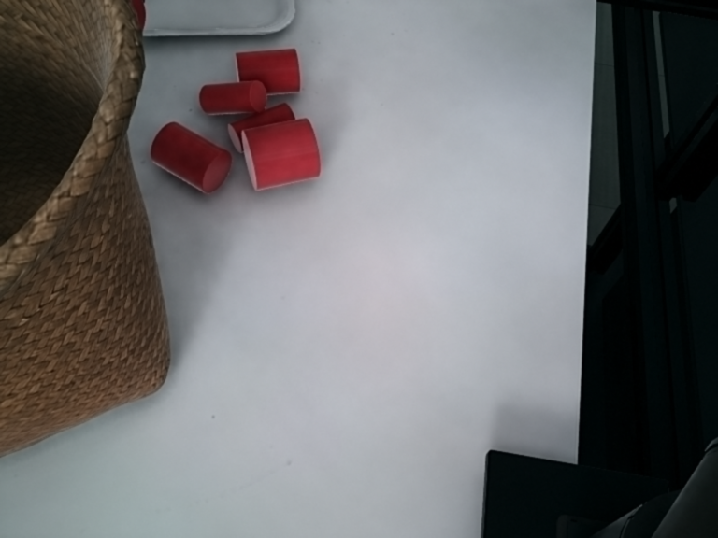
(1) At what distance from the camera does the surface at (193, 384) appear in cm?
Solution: 46.8
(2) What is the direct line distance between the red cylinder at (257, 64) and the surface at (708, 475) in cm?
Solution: 43.2
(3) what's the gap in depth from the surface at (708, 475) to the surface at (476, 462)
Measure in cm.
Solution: 15.1
